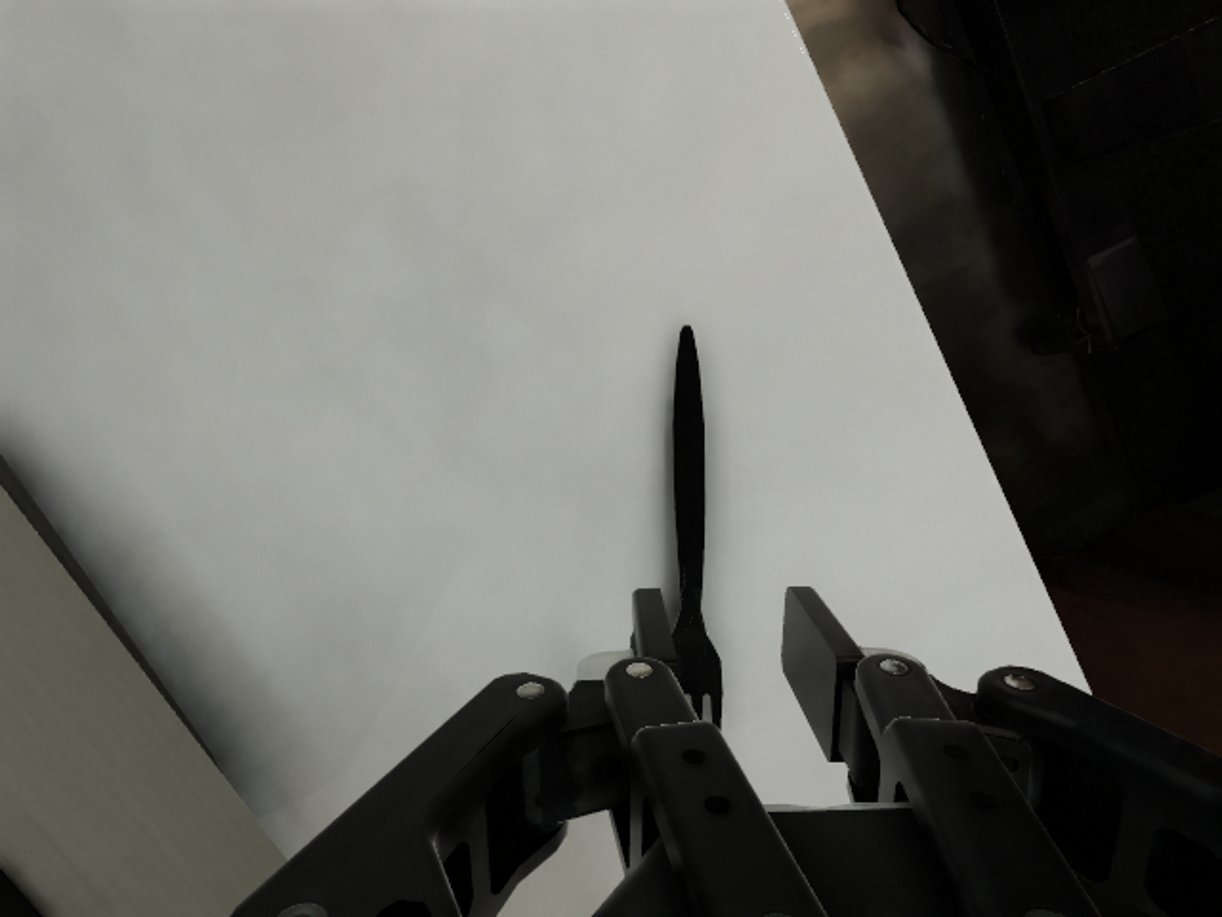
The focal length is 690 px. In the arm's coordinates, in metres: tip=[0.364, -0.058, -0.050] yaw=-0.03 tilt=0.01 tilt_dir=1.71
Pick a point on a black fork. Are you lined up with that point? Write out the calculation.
Black fork: at (690, 539)
Going straight down, the gripper lands at: (690, 554)
Error right in the image ≈ 0.000 m
Error up in the image ≈ 0.005 m
Image right, in the arm's axes = (cos(yaw), sin(yaw)) = (cos(-0.03), sin(-0.03)) = (1.000, -0.030)
Image up, in the arm's axes = (-sin(yaw), cos(yaw)) = (0.030, 1.000)
Move = error right · image right + error up · image up = 0.000 · (1.000, -0.030) + 0.005 · (0.030, 1.000) = (0.000, 0.005) m
New position = tip + move = (0.364, -0.058) + (0.000, 0.005) = (0.364, -0.053) m
Distance to move = √(0.000² + 0.005²) = 0.005 m
Lined up (within 0.02 m)? 0.005 < 0.02, so yes
